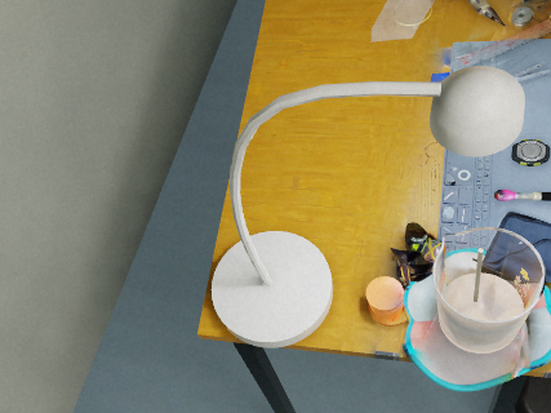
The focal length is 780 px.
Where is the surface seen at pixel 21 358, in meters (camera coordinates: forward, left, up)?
(1.642, 0.562, -0.334)

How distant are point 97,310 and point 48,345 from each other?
0.23 meters

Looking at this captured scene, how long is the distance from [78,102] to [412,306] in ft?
3.15

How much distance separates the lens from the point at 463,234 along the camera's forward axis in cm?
94.4

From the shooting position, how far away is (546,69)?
1.22 meters

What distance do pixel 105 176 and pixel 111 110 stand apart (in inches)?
6.28

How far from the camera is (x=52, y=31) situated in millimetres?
1557

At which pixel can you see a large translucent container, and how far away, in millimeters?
(516, 263), 975 millimeters

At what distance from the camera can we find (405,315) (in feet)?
3.46

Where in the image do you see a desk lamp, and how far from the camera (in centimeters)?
[270,305], 107.2 centimeters

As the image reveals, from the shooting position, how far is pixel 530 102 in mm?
1198

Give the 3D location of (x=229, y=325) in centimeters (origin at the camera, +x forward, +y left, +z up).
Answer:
(107.1, 6.6, -16.6)

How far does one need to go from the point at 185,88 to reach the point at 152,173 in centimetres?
28.1

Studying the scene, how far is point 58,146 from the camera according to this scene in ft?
5.41

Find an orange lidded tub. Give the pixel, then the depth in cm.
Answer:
(390, 307), 102.5 cm

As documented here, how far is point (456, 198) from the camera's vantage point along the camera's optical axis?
1140 mm

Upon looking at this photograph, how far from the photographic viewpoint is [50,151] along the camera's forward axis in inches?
63.91
